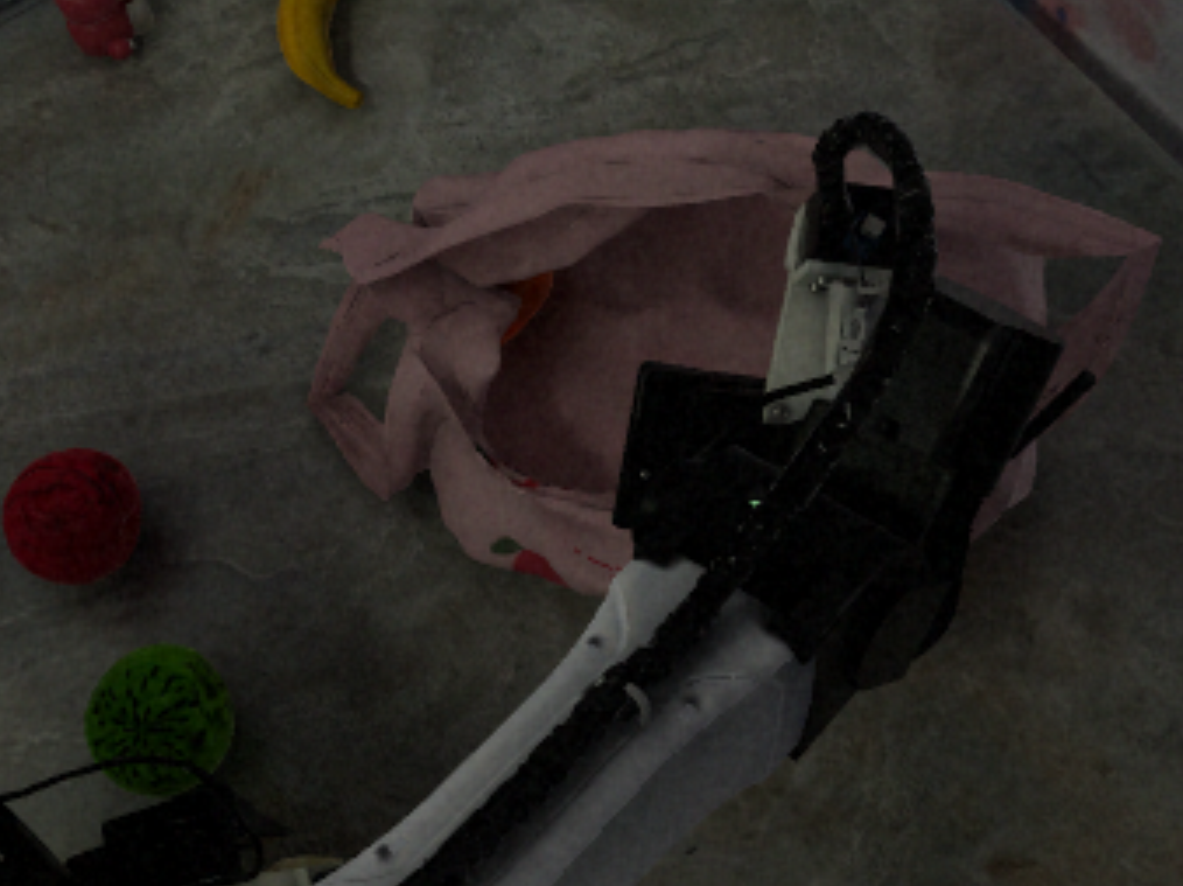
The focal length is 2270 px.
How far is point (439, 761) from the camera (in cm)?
102.9
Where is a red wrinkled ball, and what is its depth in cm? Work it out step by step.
Location: (64, 520)
Opposite edges: (3, 516), (140, 516)
Apparent size = 140 − 3 = 137 px
Real size ≈ 6.4 cm
Depth = focal length × real size ÷ apparent size = 2270 × 6.4 ÷ 137 = 106.0 cm
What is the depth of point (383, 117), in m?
1.252
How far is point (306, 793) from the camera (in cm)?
102.9
